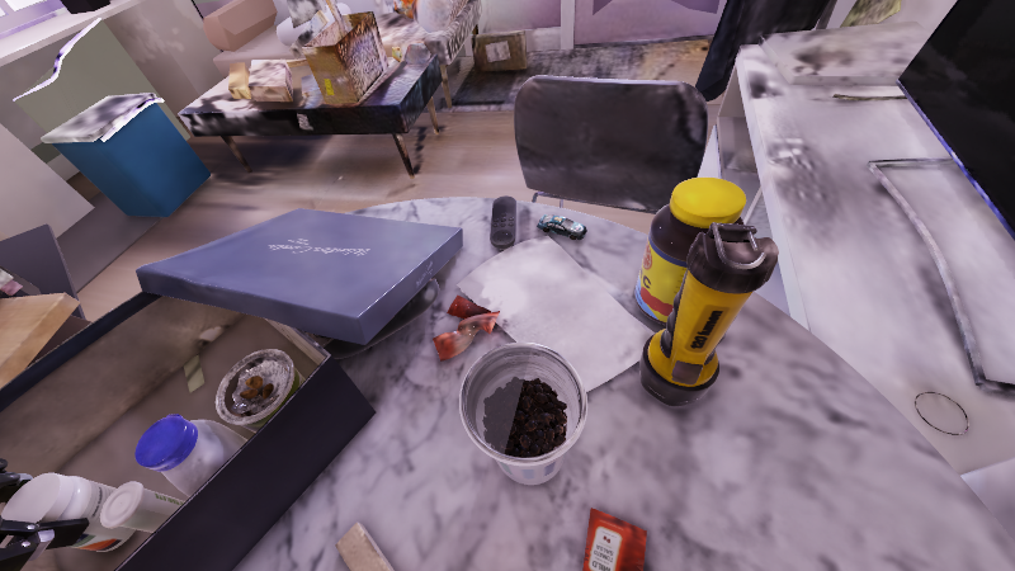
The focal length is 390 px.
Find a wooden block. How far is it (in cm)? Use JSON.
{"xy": [371, 556], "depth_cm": 34.4}
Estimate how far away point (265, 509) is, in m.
0.369
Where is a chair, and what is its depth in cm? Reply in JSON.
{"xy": [576, 117], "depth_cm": 82.5}
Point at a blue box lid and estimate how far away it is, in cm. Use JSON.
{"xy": [312, 293], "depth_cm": 40.5}
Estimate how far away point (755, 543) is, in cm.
31.9
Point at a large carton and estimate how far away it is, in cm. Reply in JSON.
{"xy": [348, 66], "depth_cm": 168.3}
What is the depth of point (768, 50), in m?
1.066
